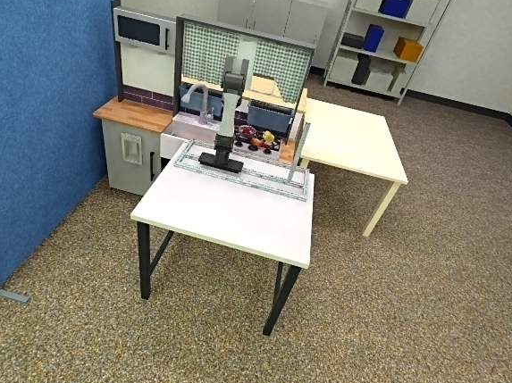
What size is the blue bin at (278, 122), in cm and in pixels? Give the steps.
Real span ~ 23.6 cm
Edge pixels: (248, 111), (290, 120)
Span in the image = sqrt((290 - 248)**2 + (120 - 111)**2) = 43 px
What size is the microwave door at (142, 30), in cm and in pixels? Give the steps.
Real span ~ 31.9 cm
Edge pixels: (114, 24), (175, 39)
Span in the image = sqrt((175 - 114)**2 + (39 - 24)**2) = 63 px
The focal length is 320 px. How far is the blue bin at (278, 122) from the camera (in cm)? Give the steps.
Distance = focal length * real span / span in the image = 320 * 23.6 / 43 = 175.6 cm
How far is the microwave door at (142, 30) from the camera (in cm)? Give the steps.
Distance = focal length * real span / span in the image = 320 * 31.9 / 63 = 162.0 cm
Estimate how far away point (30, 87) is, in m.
1.281
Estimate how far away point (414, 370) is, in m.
1.461
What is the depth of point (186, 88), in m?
1.791
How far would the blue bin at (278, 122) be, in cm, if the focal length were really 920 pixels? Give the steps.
Distance = focal length * real span / span in the image = 920 * 23.6 / 43 = 504.9 cm
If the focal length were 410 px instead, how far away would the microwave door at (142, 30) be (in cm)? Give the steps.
Distance = focal length * real span / span in the image = 410 * 31.9 / 63 = 207.6 cm
